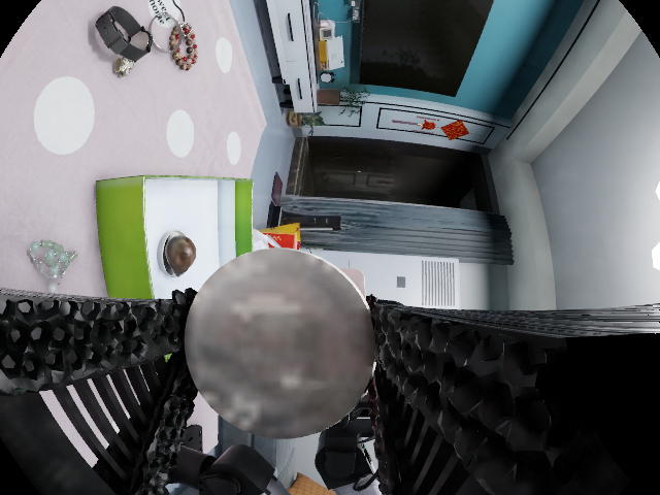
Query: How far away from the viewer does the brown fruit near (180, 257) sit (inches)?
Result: 11.5 in
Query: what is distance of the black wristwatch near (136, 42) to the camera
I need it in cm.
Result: 16.0 cm
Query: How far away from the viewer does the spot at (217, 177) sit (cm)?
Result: 30.5 cm
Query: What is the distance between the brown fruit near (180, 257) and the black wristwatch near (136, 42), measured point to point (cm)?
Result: 26.3 cm
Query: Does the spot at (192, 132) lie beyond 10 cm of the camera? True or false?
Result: True
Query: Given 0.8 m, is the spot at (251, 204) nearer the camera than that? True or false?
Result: True
